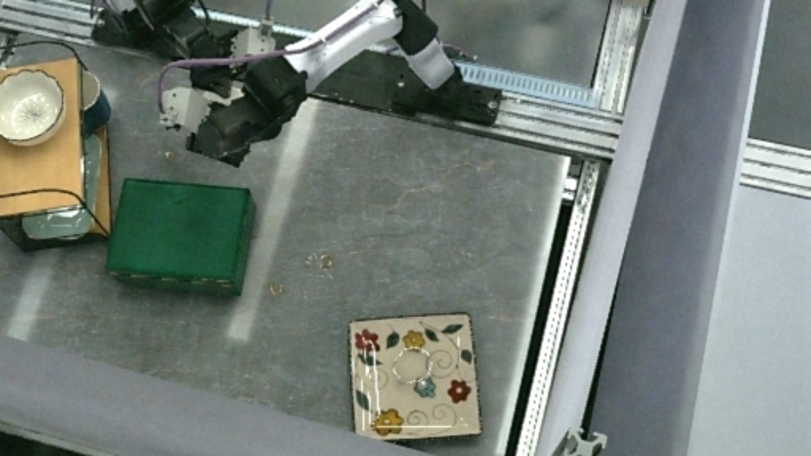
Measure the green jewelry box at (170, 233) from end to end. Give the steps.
Physical span ≈ 24.3 cm
Edges: (112, 228), (250, 242)
Span in pixels = √((250 - 112)² + (242 - 228)²) = 139 px
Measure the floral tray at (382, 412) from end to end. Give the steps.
Physical span ≈ 21.3 cm
Edges: (350, 382), (478, 373)
Span in pixels = √((478 - 350)² + (382 - 373)²) = 128 px
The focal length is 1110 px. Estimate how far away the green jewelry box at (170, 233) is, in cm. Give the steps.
Distance from the camera = focal length · physical span / span in pixels = 1110 · 24.3 / 139 = 194.1 cm
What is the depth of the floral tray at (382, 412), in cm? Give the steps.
Distance from the camera = focal length · physical span / span in pixels = 1110 · 21.3 / 128 = 184.7 cm
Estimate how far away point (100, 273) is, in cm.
201.3
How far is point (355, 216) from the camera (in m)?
2.00
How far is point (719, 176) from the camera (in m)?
1.07
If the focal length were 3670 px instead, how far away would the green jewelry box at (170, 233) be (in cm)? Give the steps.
Distance from the camera = focal length · physical span / span in pixels = 3670 · 24.3 / 139 = 641.6 cm
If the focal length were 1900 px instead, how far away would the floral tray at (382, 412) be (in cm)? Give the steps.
Distance from the camera = focal length · physical span / span in pixels = 1900 · 21.3 / 128 = 316.2 cm
